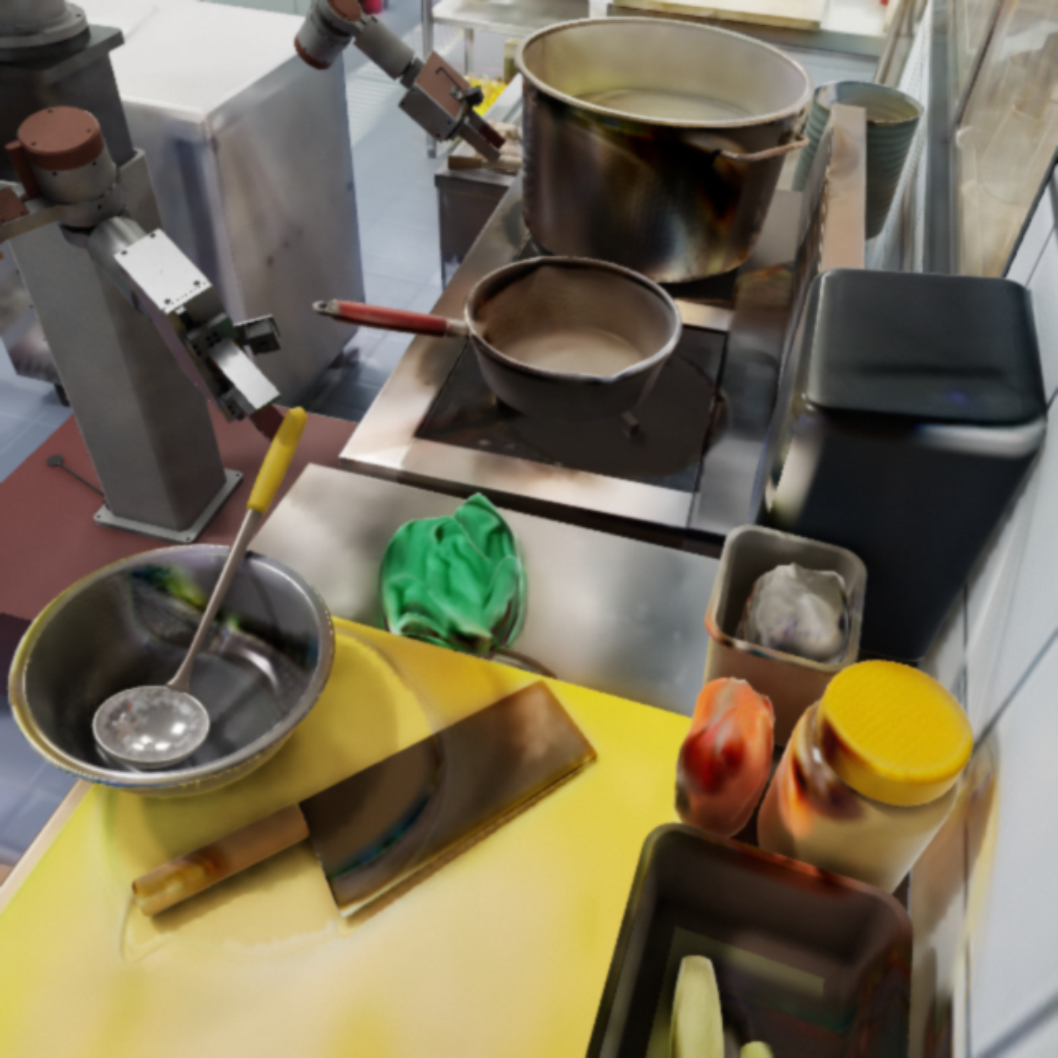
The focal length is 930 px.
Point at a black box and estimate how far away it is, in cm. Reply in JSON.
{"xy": [931, 405], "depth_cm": 49.2}
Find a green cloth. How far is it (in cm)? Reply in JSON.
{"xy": [453, 602], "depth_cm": 77.7}
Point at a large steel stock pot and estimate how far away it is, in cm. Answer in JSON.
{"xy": [614, 104], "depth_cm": 126.3}
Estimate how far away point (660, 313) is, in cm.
100.1
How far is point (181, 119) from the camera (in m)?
1.56
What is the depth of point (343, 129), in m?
1.99
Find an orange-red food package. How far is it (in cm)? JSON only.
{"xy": [710, 781], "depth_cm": 45.7}
